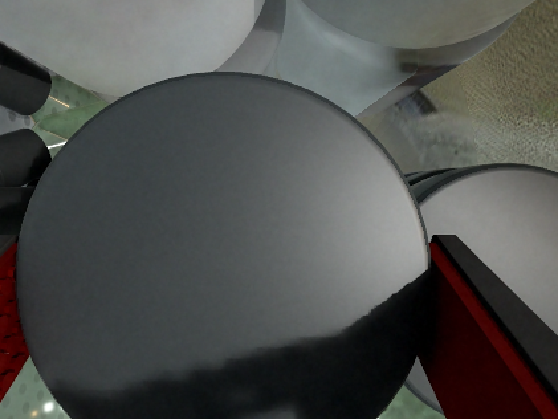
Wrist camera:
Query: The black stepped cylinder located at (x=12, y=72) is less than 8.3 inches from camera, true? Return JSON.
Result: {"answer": true}
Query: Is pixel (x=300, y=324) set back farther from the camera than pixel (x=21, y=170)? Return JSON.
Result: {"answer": false}
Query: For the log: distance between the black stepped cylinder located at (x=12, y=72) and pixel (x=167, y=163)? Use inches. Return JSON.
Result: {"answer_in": 4}
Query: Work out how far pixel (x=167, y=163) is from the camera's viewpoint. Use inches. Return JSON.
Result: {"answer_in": 3}
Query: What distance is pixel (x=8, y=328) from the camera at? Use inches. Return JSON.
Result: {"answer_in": 3}
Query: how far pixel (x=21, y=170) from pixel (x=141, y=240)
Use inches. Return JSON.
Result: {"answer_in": 4}
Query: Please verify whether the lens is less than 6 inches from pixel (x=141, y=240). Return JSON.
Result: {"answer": true}
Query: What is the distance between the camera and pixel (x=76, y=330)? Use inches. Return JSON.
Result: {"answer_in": 3}
